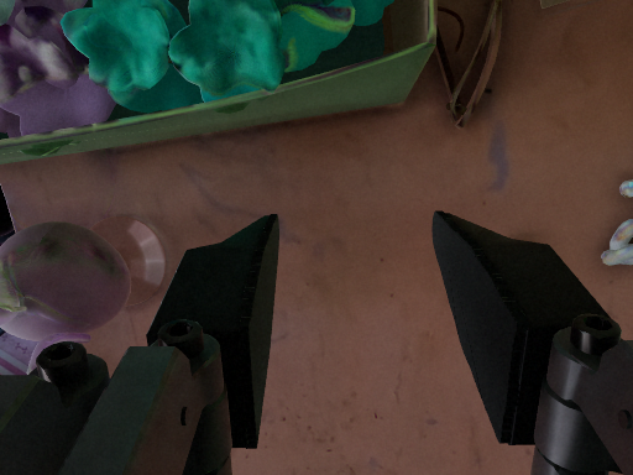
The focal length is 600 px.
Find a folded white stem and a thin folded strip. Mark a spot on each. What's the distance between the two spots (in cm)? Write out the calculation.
Folded white stem: at (616, 241), depth: about 30.6 cm
Thin folded strip: at (466, 113), depth: about 30.2 cm
Gap across the image: about 10.1 cm
Depth gap = 30.6 - 30.2 = 0.4 cm
Straight-line distance = sqrt(gap across the image^2 + depth gap^2) = sqrt(10.1^2 + 0.4^2) = 10.1 cm
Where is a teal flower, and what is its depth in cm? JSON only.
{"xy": [121, 68], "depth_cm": 18.5}
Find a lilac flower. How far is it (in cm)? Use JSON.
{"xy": [25, 55], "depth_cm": 19.9}
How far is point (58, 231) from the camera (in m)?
0.247
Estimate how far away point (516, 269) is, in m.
0.093
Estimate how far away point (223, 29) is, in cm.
17.6
